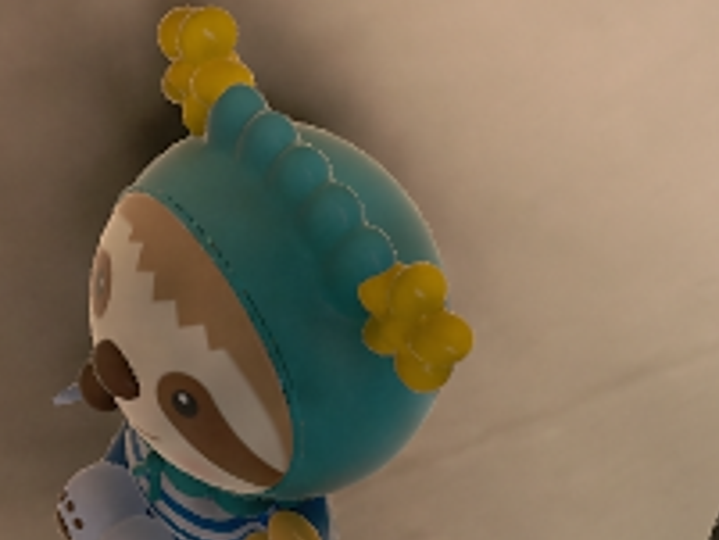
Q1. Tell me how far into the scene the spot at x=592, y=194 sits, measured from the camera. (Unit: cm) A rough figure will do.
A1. 12 centimeters

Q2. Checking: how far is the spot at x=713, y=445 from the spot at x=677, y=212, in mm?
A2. 28 millimeters

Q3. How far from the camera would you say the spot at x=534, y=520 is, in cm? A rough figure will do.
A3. 14 centimeters

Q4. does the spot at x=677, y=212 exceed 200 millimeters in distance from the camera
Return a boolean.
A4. False

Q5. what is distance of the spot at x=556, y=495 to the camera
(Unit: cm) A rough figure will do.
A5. 14 centimeters

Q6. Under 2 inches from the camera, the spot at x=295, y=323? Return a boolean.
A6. False

